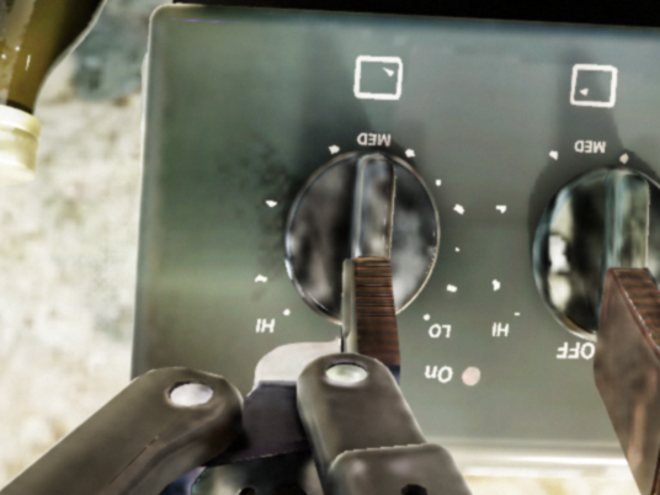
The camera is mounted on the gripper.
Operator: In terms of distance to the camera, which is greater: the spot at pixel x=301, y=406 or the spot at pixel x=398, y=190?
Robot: the spot at pixel x=398, y=190
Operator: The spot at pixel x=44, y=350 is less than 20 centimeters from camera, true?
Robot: no
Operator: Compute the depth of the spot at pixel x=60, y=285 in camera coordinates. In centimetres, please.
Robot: 40.4 centimeters
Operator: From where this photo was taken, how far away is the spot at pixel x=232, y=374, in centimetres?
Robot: 31.4 centimeters
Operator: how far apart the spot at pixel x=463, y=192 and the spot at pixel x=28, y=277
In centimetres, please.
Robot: 19.0 centimeters
